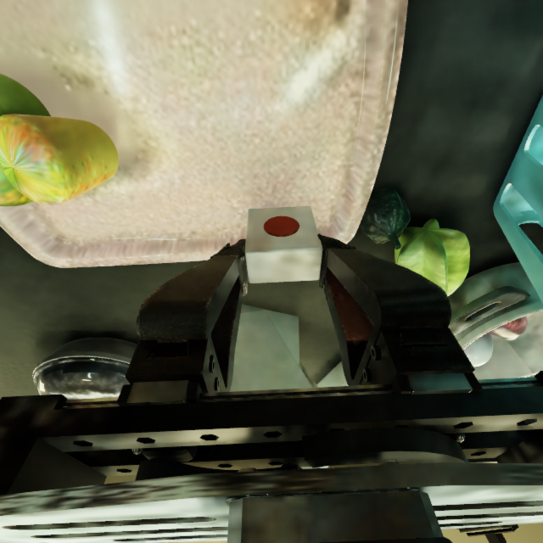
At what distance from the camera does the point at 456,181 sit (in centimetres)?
17.1

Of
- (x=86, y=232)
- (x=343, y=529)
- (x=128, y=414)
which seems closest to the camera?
(x=343, y=529)

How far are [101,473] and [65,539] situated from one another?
0.02m

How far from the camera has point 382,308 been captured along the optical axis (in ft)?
0.24

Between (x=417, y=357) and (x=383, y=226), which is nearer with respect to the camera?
(x=417, y=357)

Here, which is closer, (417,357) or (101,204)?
(417,357)

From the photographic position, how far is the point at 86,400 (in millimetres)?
69

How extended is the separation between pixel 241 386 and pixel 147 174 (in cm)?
14.6

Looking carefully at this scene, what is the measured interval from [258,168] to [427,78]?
9.4cm

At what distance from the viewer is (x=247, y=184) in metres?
0.16

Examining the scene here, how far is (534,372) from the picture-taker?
0.804 ft

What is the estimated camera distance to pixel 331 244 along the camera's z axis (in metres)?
0.12

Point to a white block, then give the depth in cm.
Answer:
[291, 251], 12.1 cm

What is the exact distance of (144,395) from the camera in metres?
0.07

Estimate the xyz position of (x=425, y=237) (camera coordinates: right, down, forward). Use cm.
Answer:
(9.6, -2.1, 16.9)

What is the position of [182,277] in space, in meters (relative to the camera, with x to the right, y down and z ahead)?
(-0.031, 0.002, 0.095)

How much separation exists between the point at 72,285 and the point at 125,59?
6.65 inches

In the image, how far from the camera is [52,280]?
0.21 m
